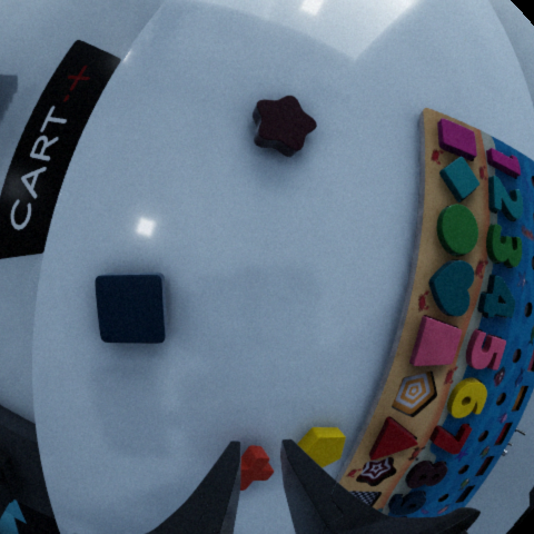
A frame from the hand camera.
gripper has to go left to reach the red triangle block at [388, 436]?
No
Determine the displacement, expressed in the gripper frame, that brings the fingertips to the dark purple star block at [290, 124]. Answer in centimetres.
1.6 cm to the right, 14.5 cm up, 3.3 cm forward
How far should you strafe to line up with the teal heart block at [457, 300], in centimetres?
12.9 cm to the right
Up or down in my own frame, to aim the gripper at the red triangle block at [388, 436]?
Down
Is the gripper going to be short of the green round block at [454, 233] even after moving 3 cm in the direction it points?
Yes
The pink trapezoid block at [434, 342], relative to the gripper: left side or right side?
Right
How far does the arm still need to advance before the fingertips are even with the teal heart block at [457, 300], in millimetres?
38 mm
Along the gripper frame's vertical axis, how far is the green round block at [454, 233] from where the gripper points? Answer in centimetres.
9.5 cm up
